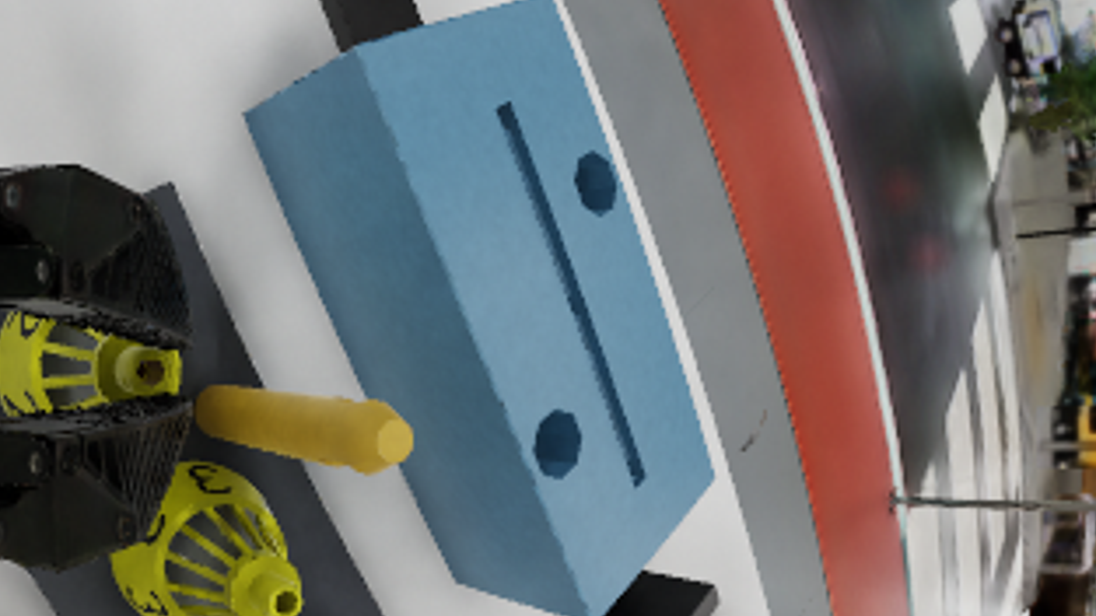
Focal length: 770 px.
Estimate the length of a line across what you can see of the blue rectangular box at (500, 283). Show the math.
True span ~ 13.5 cm
Edges: (343, 346), (636, 229)
Apparent span = sqrt((636 - 343)**2 + (346 - 229)**2) = 315 px
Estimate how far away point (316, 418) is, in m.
0.204
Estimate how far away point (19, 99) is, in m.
0.247
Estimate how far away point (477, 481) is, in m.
0.305
